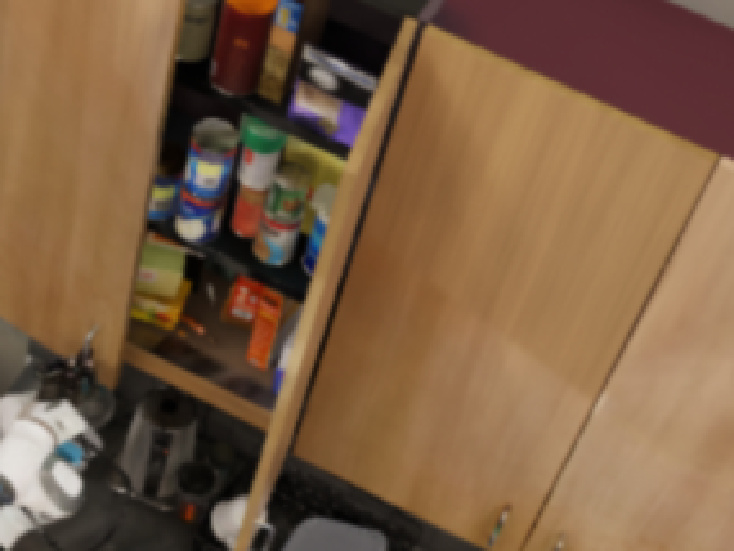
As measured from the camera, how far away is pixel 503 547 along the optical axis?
337.5cm

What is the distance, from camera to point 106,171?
3.082 m

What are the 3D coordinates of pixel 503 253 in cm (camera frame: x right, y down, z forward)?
(21.2, -3.4, 289.6)

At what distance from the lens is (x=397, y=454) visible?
3324mm

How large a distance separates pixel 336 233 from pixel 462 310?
0.524 metres

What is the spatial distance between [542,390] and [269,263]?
20.58 inches

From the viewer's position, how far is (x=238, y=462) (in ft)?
13.237

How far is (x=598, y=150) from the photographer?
8.817ft

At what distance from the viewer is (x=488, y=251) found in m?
2.906

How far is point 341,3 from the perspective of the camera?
3.088 m

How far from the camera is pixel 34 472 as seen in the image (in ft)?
10.365

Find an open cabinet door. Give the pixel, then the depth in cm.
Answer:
[359, 158], 247.5 cm

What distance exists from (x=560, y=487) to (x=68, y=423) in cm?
85.7

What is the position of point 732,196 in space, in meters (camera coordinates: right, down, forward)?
(0.516, -0.111, 2.646)
